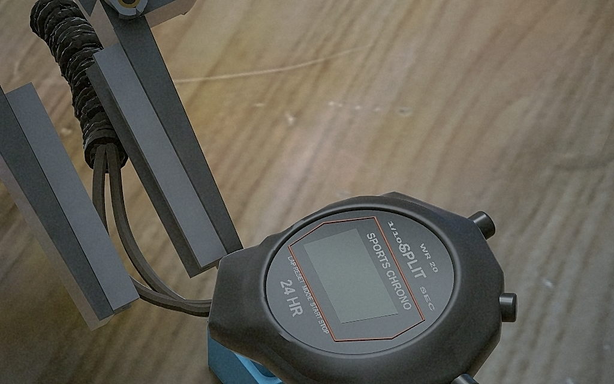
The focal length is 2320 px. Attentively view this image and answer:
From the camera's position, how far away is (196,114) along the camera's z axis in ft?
2.503

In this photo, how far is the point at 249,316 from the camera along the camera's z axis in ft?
1.830

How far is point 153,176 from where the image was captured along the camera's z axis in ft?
1.926

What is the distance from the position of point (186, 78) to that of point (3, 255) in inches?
3.95

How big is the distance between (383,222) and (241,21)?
239 millimetres

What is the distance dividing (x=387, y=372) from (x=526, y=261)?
0.181 m

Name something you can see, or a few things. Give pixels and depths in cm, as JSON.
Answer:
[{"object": "black stopwatch", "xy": [336, 321], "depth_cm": 55.3}]

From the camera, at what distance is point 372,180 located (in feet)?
2.432

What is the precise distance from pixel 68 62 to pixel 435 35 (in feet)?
0.607

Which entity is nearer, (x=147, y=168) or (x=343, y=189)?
(x=147, y=168)

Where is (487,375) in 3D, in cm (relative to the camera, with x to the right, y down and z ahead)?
(5.3, 5.4, 68.1)

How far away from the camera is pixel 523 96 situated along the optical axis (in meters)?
0.772

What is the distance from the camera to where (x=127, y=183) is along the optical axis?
738mm

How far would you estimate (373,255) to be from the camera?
566 mm

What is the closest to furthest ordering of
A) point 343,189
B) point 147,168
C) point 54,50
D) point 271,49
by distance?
1. point 147,168
2. point 54,50
3. point 343,189
4. point 271,49

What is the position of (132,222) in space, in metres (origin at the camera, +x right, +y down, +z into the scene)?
(-0.055, 0.009, 0.725)

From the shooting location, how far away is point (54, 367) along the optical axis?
0.680 metres

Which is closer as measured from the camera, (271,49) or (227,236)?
(227,236)
